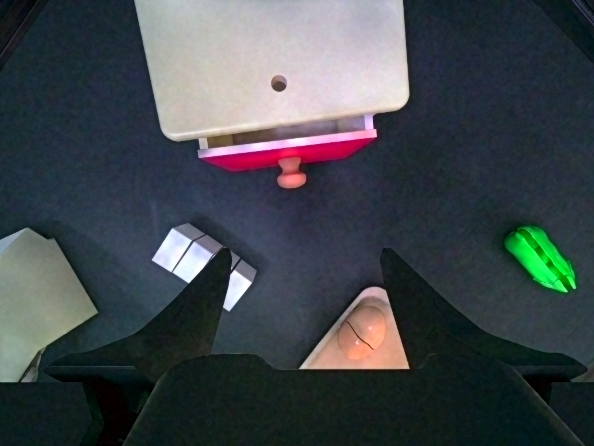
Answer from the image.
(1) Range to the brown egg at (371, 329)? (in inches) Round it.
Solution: 9 in
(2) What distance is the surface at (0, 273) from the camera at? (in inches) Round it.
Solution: 8 in
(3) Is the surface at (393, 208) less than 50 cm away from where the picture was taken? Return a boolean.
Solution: true
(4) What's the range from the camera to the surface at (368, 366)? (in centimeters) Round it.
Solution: 29 cm
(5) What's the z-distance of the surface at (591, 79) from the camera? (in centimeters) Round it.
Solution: 26 cm
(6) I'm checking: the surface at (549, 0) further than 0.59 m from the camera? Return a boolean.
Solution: false
